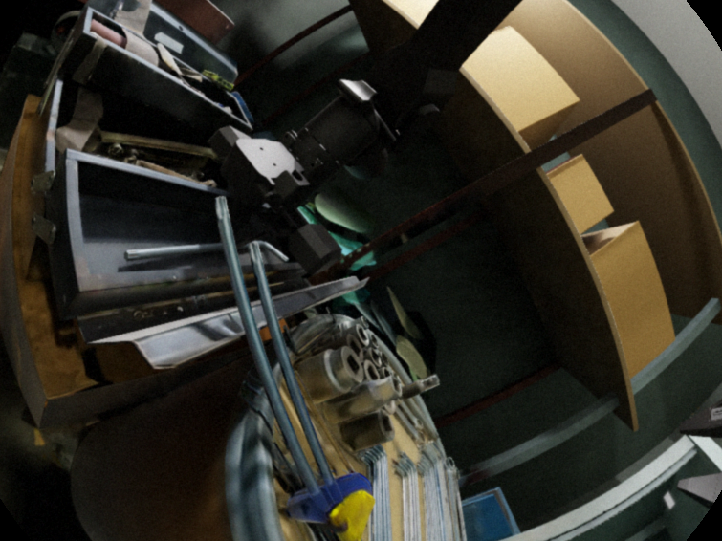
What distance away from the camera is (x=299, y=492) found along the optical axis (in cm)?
12.8

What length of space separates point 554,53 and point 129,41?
104.8cm

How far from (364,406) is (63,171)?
0.27m

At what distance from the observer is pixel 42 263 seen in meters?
0.15

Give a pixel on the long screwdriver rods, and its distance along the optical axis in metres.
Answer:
[259, 364], 0.124 metres

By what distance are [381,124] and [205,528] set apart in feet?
1.22

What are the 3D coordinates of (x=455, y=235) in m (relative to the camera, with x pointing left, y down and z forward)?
(-0.343, -0.126, 1.019)

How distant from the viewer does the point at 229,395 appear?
189 millimetres

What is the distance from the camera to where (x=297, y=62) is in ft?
3.90

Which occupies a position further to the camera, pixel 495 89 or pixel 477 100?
pixel 495 89

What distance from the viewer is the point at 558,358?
0.88m

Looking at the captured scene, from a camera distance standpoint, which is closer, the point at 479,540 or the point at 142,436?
the point at 142,436

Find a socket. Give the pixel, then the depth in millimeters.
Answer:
(381, 397), 201 millimeters

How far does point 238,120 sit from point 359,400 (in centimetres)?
44.9

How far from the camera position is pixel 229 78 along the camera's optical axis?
44.9 centimetres

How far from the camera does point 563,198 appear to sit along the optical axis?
0.51 m

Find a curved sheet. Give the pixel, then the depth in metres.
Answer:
(79, 133), 0.188 metres

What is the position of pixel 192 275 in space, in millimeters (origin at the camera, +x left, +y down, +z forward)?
(124, 4, 191)

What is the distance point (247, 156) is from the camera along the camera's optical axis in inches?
7.73
